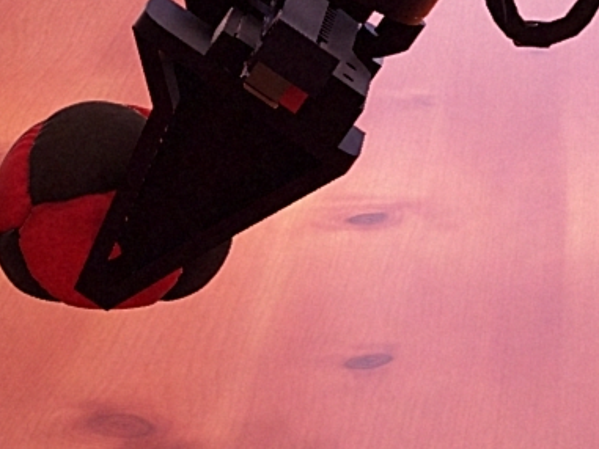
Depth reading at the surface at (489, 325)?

Somewhere near 1111 mm.

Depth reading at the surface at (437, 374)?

Somewhere near 1063 mm.

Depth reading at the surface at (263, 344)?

Somewhere near 1097 mm.

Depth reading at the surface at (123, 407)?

Somewhere near 1040 mm.

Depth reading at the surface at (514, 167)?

Somewhere near 1307 mm.

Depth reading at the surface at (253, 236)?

Somewhere near 1221 mm.

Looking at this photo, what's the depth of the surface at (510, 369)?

It's 1066 mm away.

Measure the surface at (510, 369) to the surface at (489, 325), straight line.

My estimate is 47 mm.

